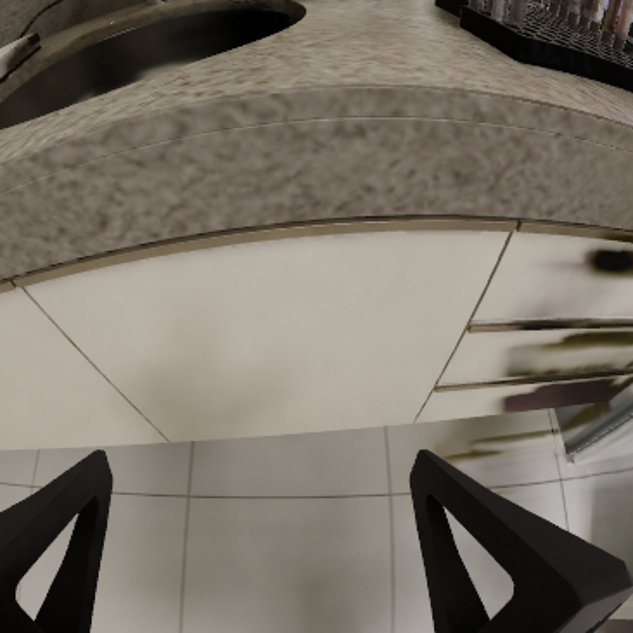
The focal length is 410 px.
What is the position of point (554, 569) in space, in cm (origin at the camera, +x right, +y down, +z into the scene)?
(4.7, 4.3, 5.7)

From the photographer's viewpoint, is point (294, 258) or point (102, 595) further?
point (102, 595)

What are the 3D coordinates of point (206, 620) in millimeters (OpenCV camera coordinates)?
(-238, 699, 728)

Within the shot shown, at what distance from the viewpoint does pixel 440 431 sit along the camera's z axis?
1.017 meters

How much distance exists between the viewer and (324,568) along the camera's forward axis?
81.4cm

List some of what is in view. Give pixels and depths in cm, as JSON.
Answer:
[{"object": "drawer", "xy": [481, 346], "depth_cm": 44.3}, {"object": "orange capped tube", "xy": [497, 14], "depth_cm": 24.6}, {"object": "black tube rack", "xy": [545, 51], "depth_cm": 23.2}]

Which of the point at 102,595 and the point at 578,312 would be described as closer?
the point at 578,312

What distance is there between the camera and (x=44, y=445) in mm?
578

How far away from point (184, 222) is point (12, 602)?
0.238m

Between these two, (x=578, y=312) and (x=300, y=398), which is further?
(x=300, y=398)

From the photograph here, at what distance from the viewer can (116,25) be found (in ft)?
1.379

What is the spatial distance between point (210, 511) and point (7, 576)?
96.4 centimetres

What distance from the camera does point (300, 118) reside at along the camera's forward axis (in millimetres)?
206

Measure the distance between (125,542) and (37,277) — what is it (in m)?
0.866

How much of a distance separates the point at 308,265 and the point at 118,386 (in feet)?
0.930

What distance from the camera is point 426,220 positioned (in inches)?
11.03

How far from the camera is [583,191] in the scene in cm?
25.2

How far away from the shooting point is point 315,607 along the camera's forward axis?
757 millimetres
